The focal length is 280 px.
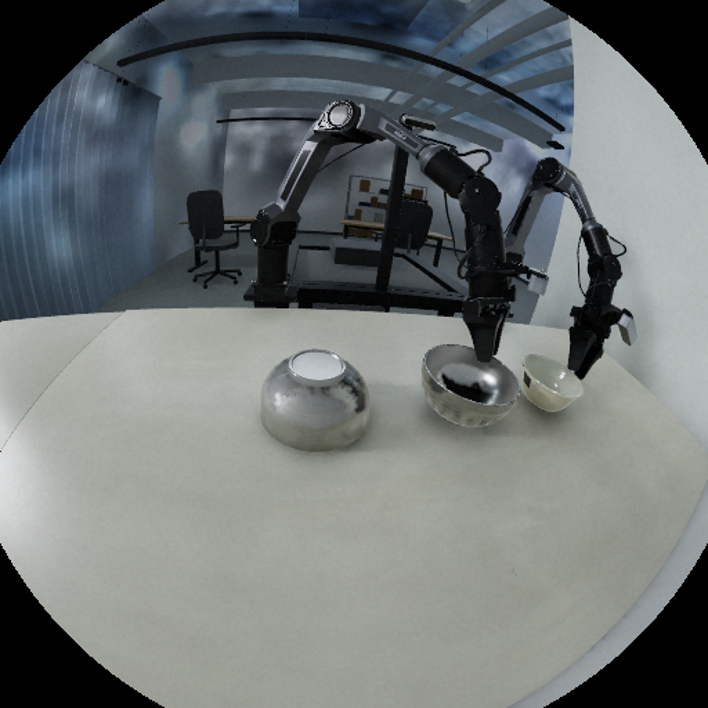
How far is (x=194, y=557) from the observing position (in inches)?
6.25

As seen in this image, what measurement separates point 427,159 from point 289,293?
16.09 inches

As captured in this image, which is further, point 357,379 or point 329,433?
point 357,379

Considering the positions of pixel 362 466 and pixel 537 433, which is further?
pixel 537 433

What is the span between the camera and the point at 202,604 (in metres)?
0.13

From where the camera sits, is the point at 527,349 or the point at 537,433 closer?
the point at 537,433

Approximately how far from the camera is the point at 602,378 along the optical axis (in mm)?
509

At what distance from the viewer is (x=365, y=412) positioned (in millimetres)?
308

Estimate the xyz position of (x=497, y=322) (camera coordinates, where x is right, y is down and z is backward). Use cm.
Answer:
(18.4, -4.0, -32.1)

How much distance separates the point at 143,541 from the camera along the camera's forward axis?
15.3cm

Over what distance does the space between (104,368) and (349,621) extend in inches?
19.53

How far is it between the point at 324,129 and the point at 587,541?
2.217 feet

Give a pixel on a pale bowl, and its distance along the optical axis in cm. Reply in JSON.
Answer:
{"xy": [549, 385], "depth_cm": 42.4}

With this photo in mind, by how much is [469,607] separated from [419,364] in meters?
0.37

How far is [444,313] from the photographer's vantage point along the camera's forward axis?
822 mm

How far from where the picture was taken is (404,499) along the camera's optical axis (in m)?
0.24

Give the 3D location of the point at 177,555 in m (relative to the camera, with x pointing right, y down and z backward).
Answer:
(-0.149, 0.170, -0.156)

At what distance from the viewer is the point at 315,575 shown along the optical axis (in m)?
0.17
